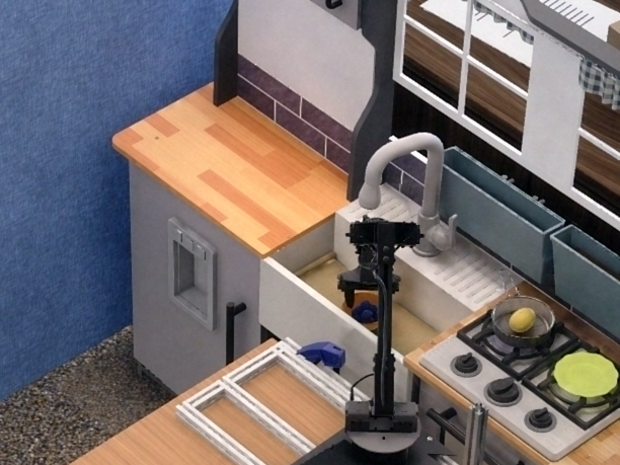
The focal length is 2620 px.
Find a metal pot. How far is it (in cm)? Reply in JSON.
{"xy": [528, 338], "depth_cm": 402.4}
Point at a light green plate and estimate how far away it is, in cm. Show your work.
Pixel: (597, 369)
Endpoints: (555, 369), (616, 379)
Apparent size = √((616 − 555)² + (379 − 369)²) = 62 px
Actual size ≈ 9.4 cm
Distance from the camera = focal length × actual size / apparent size = 2620 × 9.4 / 62 = 397.2 cm
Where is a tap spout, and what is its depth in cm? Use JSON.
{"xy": [427, 143], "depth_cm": 407.9}
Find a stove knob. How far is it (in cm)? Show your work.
Pixel: (506, 385)
Endpoints: (488, 394), (517, 387)
Apparent size = √((517 − 488)² + (394 − 387)²) = 30 px
Actual size ≈ 4.6 cm
Distance from the camera = focal length × actual size / apparent size = 2620 × 4.6 / 30 = 401.7 cm
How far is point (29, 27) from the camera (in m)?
4.216
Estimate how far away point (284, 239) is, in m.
4.272
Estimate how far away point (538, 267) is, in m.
4.109
